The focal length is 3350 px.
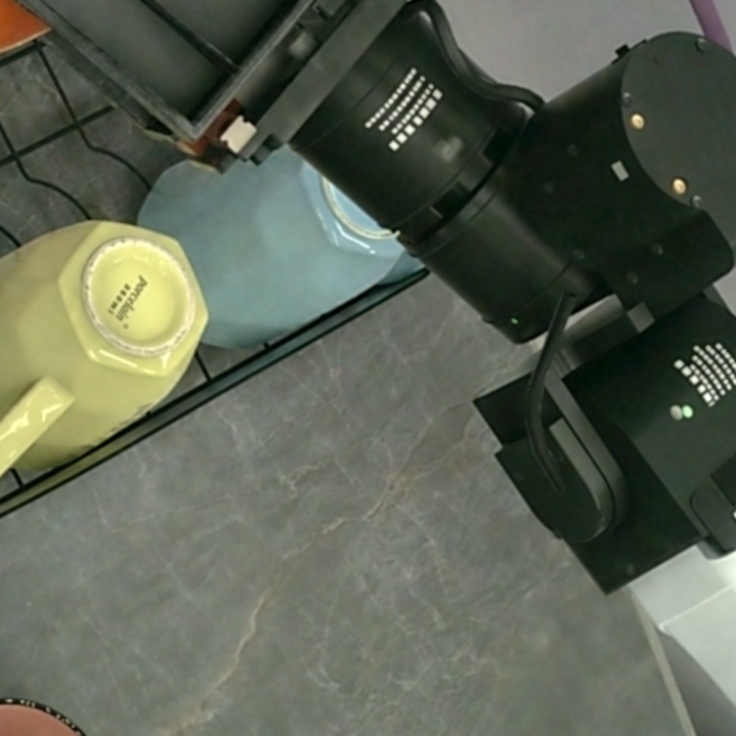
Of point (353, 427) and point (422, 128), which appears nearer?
point (422, 128)

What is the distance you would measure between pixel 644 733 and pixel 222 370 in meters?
0.269

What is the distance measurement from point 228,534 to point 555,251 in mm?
452

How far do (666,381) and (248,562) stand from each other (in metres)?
0.451

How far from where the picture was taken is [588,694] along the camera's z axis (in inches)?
60.13

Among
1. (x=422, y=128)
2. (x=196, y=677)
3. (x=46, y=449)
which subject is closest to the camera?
(x=422, y=128)

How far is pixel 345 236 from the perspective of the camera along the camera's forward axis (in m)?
1.332

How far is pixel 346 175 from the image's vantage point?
39.69 inches

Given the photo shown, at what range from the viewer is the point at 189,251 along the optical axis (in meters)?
1.378

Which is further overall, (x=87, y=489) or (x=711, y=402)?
(x=87, y=489)

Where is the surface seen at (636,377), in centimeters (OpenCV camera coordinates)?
(8.1, 0.3, 101.5)

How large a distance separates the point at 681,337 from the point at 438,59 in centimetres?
11.5

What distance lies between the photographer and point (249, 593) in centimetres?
143.3

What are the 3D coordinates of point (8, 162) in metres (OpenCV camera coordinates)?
(-0.148, -0.085, 1.382)

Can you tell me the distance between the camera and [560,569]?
153.4 centimetres

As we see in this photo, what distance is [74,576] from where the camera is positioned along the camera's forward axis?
138.5 cm

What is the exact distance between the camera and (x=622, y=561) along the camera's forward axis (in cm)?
103.0

